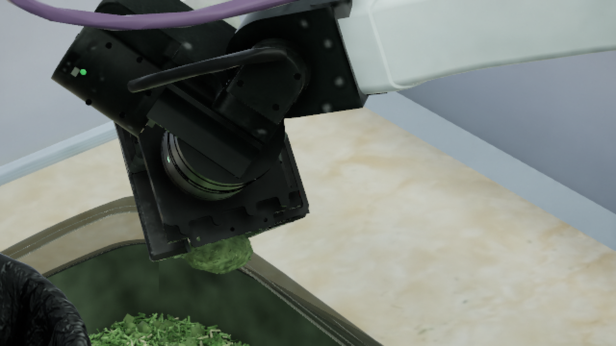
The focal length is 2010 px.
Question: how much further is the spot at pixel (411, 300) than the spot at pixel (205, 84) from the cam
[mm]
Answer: 428 millimeters

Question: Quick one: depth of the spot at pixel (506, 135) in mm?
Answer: 1722 millimeters

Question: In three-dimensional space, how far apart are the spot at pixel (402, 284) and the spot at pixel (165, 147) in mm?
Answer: 411 millimeters

